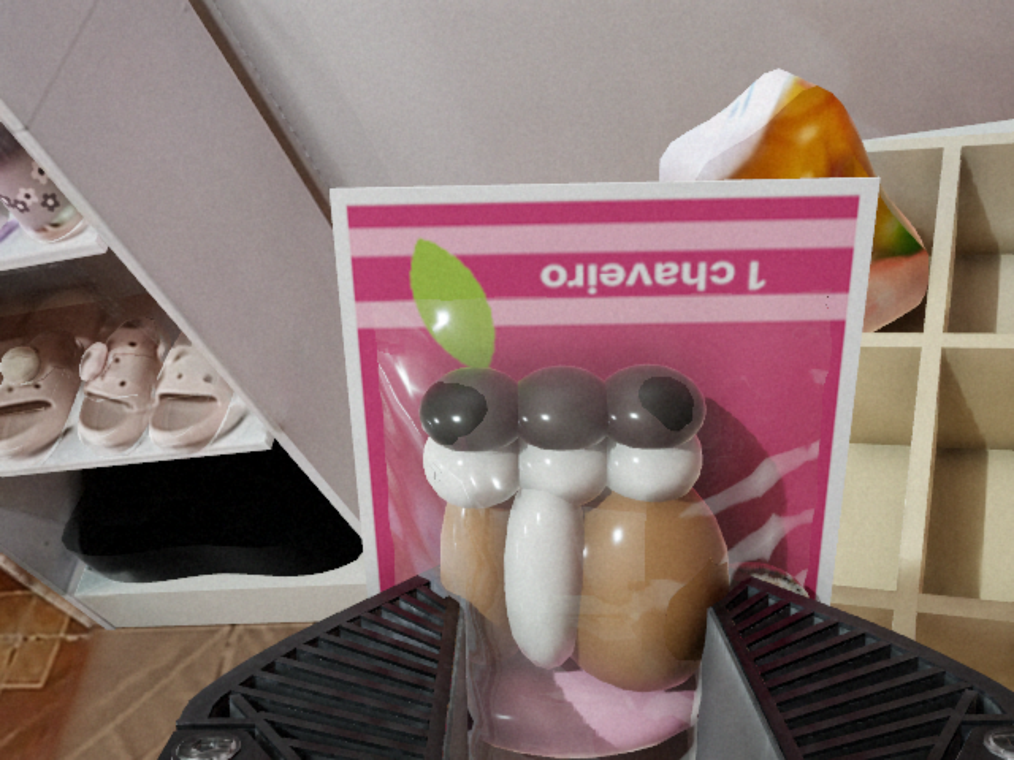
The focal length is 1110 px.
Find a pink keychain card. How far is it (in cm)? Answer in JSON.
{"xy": [644, 342], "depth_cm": 12.7}
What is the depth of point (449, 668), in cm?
11.1
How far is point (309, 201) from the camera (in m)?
1.27
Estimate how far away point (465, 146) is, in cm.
125.0
